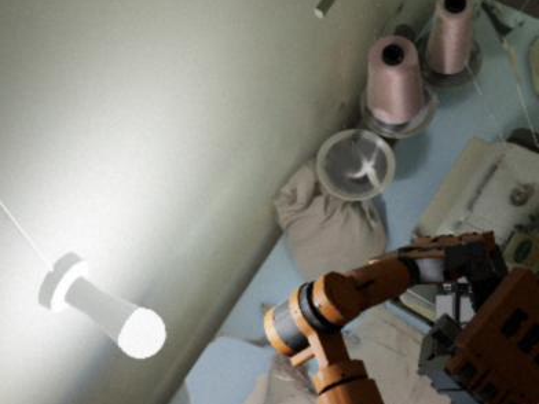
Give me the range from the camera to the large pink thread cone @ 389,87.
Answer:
Around 1.86 meters.
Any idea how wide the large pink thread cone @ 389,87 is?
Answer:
Around 0.09 meters.
